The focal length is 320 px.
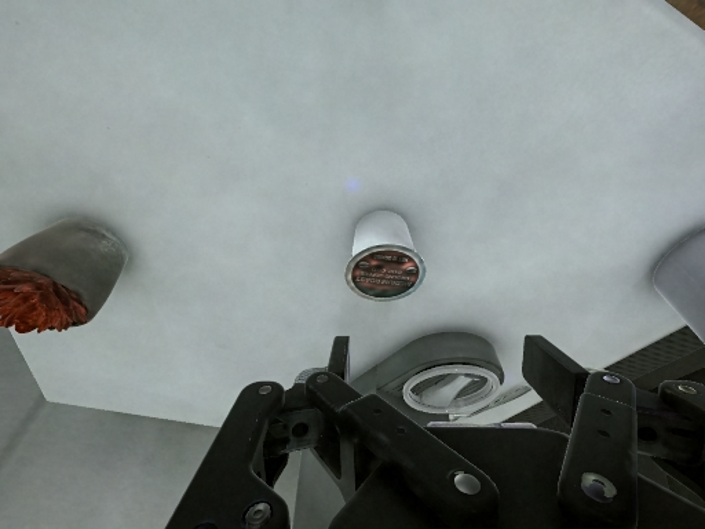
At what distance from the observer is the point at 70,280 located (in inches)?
7.60

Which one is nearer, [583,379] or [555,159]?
[583,379]

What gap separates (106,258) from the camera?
0.220m

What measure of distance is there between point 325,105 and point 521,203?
5.54 inches

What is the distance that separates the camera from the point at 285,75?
0.535 ft

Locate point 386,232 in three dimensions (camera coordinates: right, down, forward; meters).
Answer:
(0.021, -0.020, 0.196)

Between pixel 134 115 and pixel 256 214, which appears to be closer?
pixel 134 115

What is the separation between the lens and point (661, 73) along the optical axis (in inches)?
6.36

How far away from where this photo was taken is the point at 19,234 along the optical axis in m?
0.235

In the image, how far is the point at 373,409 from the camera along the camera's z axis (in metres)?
0.086

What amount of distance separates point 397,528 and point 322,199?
0.592 ft

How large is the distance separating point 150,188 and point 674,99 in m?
0.306

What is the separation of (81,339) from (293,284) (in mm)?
242

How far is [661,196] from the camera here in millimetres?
210

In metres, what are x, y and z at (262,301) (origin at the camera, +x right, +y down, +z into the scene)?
(-0.080, 0.032, 0.284)

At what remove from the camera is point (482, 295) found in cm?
27.7

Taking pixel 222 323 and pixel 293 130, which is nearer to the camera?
pixel 293 130
